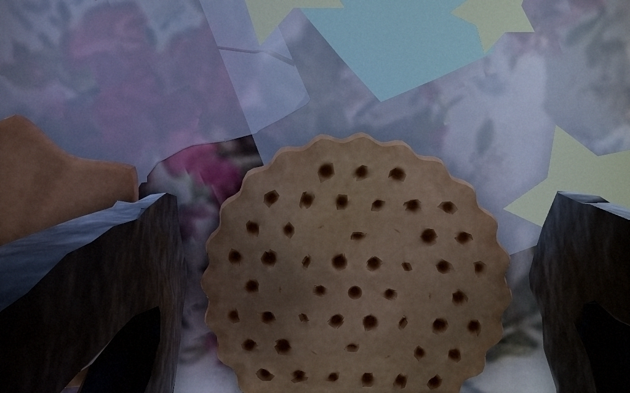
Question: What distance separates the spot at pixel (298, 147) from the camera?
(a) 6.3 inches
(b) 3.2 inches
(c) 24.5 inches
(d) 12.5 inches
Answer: b

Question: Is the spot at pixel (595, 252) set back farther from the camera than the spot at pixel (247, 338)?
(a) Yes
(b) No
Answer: b

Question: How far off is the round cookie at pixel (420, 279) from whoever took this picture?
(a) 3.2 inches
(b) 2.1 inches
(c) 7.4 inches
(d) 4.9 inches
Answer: a

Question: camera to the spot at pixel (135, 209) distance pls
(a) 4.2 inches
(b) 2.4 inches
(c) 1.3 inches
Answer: b

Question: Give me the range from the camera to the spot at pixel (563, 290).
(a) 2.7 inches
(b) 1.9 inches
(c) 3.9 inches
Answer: a

